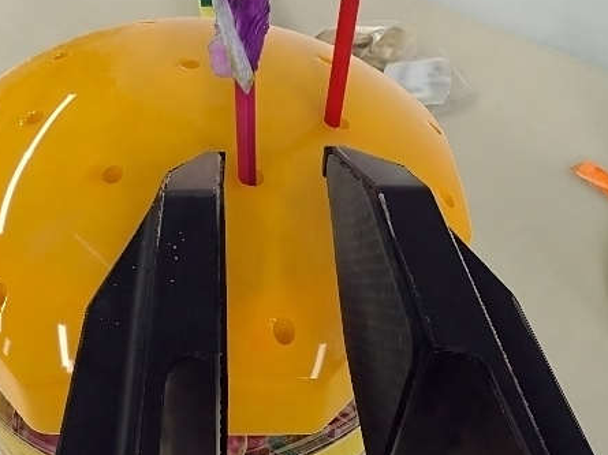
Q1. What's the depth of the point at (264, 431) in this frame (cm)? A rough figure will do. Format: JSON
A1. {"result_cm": 13}

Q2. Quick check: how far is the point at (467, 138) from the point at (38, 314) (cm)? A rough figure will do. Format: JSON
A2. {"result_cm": 47}

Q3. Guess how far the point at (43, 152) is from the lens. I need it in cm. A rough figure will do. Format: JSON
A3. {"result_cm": 13}

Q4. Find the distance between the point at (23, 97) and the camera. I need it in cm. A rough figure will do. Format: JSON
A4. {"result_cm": 15}

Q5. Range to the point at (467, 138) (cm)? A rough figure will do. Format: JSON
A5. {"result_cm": 53}

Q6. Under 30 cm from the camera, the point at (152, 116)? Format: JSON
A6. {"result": true}

